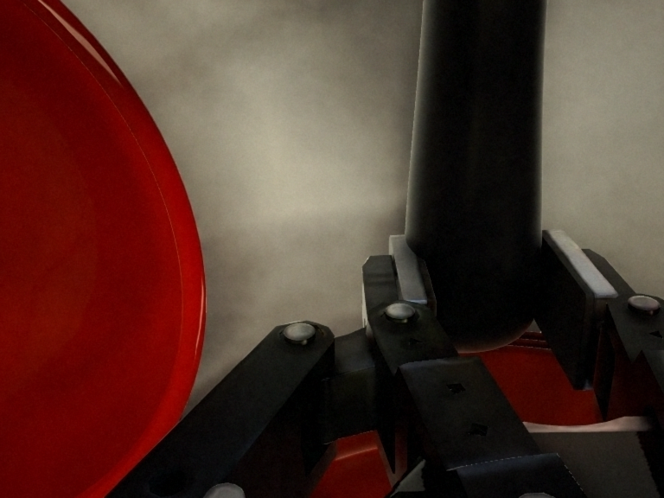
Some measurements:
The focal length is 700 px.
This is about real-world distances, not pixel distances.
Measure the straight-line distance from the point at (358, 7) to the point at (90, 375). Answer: 12.3 cm
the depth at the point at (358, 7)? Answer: 17.6 cm
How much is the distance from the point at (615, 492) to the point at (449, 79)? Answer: 8.0 cm
